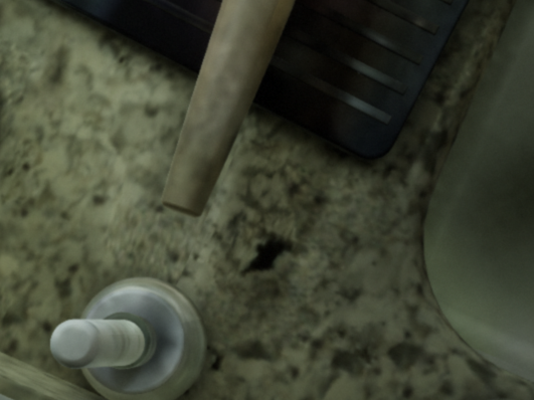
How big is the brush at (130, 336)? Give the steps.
Actual span: about 7.4 cm
Edge pixels: (92, 298), (186, 391)
Apparent span = sqrt((186 - 92)^2 + (391 - 298)^2) = 132 px
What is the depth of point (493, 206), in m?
0.858
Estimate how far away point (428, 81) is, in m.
0.626
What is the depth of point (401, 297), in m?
0.622
